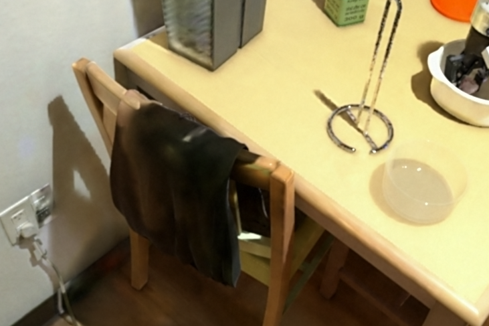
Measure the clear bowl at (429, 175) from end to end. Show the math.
Real size ≈ 14.6 cm
Edges: (385, 162), (461, 200)
Size in the image = √((461 - 385)² + (200 - 162)²) = 85 px
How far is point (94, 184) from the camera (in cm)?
145.2
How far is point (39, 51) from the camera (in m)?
1.098
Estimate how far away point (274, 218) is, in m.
1.061
